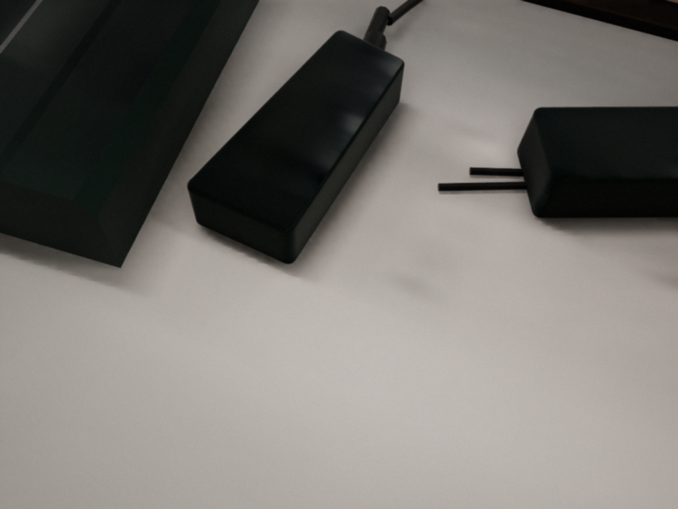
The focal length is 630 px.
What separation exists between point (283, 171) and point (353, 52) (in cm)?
8.4

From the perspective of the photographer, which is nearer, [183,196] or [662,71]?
[183,196]

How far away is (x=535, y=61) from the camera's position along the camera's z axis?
0.355 metres

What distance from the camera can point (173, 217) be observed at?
28.8 cm

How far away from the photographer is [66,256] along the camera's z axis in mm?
275

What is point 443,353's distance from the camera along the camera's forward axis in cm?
25.4

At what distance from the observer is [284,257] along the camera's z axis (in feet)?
0.886

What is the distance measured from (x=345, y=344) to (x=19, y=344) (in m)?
0.130

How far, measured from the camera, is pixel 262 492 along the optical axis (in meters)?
0.222

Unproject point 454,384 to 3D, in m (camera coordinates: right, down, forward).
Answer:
(0.045, 0.051, 0.246)

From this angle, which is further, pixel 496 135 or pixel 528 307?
pixel 496 135

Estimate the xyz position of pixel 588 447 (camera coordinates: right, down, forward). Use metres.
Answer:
(0.092, 0.072, 0.234)

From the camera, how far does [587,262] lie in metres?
0.280

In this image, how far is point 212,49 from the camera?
1.053 feet

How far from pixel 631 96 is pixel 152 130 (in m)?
0.250

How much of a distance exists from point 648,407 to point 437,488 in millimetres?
89

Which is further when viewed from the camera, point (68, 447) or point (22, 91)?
point (22, 91)

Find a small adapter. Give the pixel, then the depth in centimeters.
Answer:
(635, 177), 27.0 centimeters
